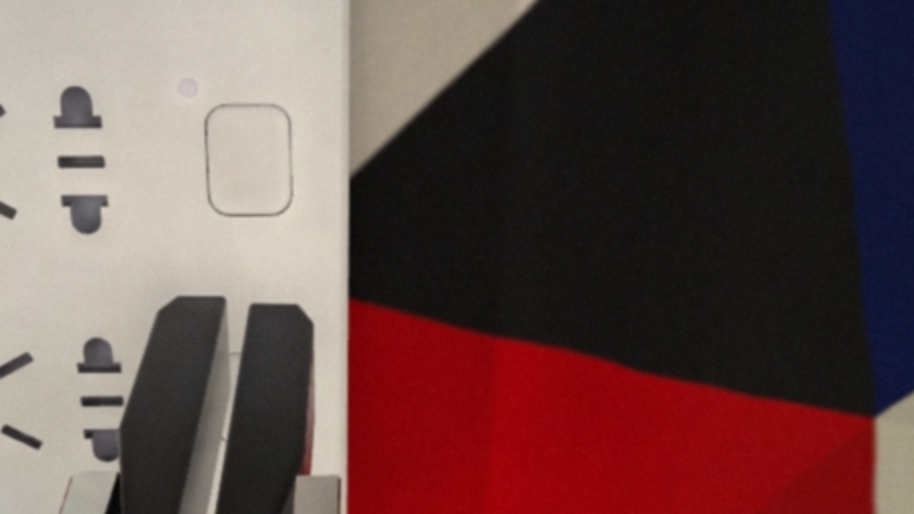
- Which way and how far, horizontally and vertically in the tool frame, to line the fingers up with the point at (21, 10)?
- left: 3.1cm; up: 4.2cm
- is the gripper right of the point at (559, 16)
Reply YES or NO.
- NO
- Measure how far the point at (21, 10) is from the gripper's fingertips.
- about 5.8cm
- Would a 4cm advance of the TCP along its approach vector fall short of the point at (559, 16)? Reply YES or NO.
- YES
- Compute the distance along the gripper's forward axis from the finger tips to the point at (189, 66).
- about 2.4cm
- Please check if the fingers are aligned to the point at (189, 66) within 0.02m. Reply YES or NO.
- NO
